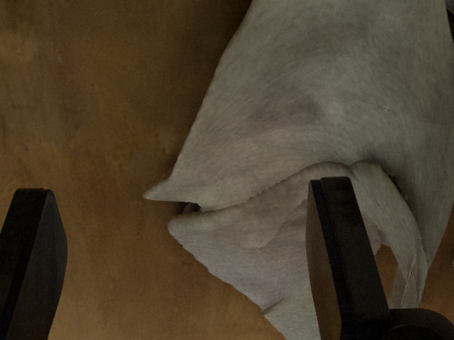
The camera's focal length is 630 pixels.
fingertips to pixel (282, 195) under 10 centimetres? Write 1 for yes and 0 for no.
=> 0
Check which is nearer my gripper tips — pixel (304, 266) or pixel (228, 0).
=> pixel (228, 0)
